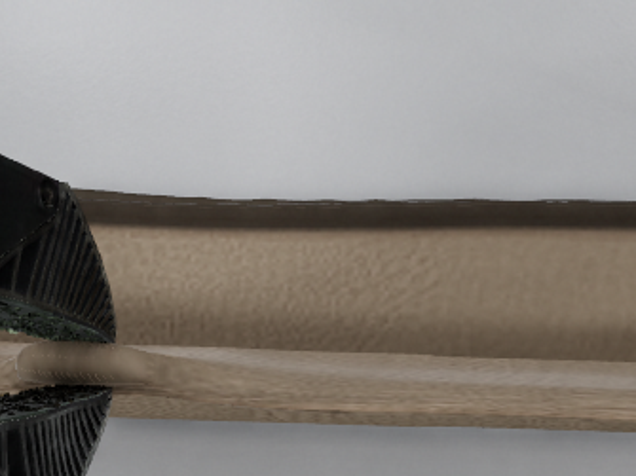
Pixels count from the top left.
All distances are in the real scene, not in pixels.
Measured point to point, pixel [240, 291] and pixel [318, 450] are 63 mm apart.
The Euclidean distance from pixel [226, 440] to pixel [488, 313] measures 102 mm.
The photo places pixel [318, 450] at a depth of 274 mm.
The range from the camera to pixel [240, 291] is 291 mm.
